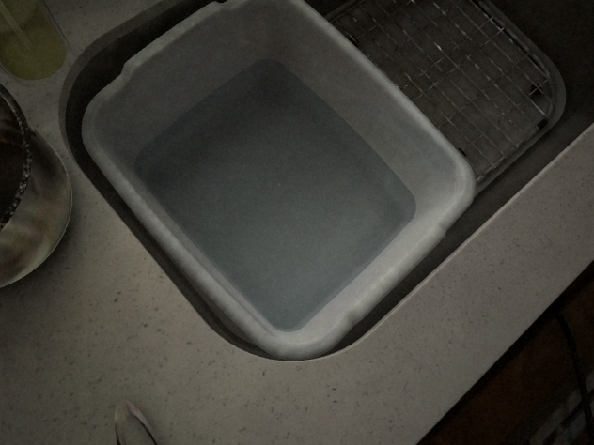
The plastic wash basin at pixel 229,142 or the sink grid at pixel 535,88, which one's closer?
The plastic wash basin, I think.
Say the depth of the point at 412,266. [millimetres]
Maybe 480mm.
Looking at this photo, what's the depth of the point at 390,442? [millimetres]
411mm, roughly.
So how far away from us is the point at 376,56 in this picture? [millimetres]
About 793mm from the camera.
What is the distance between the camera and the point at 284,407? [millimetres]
The camera is 409mm from the point at 284,407.
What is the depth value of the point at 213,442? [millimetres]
The point at 213,442 sits about 396mm away.
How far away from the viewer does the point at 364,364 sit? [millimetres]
It's roughly 426mm from the lens.
